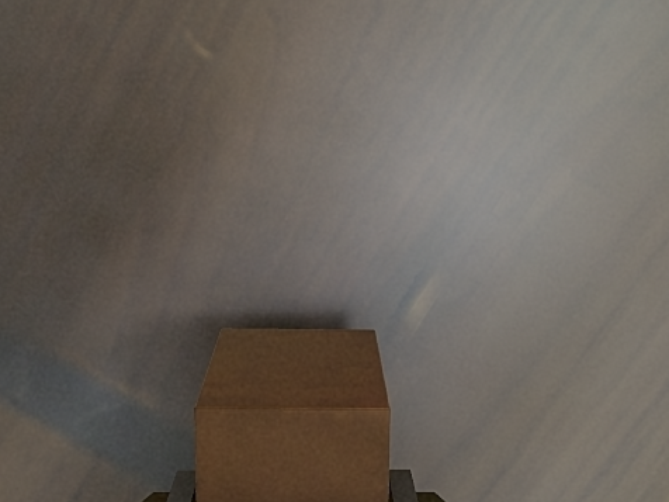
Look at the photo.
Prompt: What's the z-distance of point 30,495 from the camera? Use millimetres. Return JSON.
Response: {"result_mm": 261}

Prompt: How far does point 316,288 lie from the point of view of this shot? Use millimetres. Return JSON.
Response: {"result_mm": 253}

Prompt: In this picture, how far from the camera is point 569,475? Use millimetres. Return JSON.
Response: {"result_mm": 269}

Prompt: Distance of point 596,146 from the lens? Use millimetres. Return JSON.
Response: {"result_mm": 249}

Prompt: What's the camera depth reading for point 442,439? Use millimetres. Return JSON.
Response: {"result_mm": 264}

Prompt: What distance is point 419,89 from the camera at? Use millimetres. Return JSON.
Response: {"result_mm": 243}

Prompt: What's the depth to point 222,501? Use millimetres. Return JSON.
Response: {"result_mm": 192}

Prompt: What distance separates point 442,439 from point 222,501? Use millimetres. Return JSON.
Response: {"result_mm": 90}

